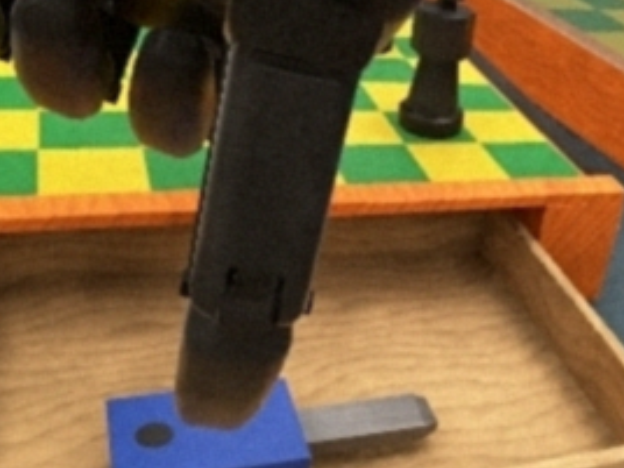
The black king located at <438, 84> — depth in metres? Around 0.278 m
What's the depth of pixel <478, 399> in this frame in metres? Around 0.230 m
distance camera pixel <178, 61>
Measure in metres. Around 0.145 m
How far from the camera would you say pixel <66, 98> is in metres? Around 0.166 m
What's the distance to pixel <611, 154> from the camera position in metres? Around 0.386 m
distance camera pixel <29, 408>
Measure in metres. Around 0.222 m
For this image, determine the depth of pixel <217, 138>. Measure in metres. Around 0.123 m
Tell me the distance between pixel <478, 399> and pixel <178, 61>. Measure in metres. Around 0.128 m
